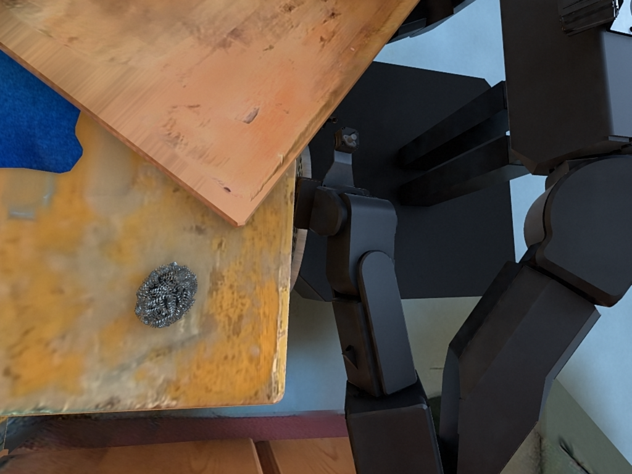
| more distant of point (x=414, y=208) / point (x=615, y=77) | point (x=414, y=208) |
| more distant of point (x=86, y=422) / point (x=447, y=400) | point (x=86, y=422) |
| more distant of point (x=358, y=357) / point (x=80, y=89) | point (x=358, y=357) |
